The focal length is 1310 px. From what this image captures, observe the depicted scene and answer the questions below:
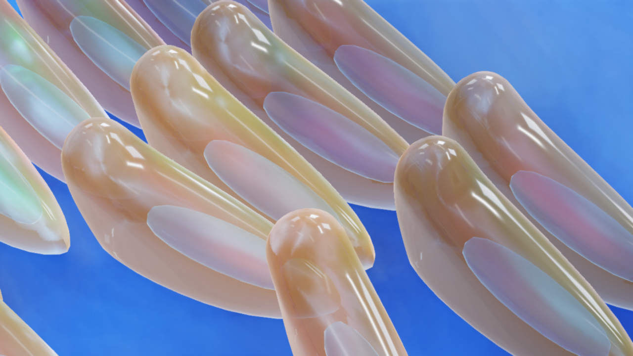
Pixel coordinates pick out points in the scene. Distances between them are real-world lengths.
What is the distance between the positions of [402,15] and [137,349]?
5.92 inches

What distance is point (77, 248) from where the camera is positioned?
439 millimetres

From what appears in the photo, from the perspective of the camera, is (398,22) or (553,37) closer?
(553,37)

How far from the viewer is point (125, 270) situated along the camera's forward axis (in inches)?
17.03

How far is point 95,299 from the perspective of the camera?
426 millimetres

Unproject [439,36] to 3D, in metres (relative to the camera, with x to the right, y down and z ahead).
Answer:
(0.043, -0.049, 0.456)

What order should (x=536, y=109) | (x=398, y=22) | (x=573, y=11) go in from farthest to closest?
(x=398, y=22) > (x=536, y=109) > (x=573, y=11)

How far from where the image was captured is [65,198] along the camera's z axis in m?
0.45

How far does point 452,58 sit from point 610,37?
0.07 meters

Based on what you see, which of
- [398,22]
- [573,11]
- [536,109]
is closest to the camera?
[573,11]

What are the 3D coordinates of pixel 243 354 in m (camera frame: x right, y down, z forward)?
(-0.023, 0.055, 0.411)

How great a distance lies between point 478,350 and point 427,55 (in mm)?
113

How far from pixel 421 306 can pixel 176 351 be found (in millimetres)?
79

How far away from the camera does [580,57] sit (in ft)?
1.36

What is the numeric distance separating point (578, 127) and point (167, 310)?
0.15 meters

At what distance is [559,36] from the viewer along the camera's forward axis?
0.42 m

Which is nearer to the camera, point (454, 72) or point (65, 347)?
point (65, 347)

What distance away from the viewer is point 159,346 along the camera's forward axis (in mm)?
414

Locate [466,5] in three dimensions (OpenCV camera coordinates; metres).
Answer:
(0.050, -0.058, 0.439)

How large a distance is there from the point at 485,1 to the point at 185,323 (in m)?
0.14

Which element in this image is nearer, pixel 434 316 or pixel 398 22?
pixel 434 316

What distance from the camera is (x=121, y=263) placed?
17.10 inches

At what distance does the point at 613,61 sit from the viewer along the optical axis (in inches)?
15.94
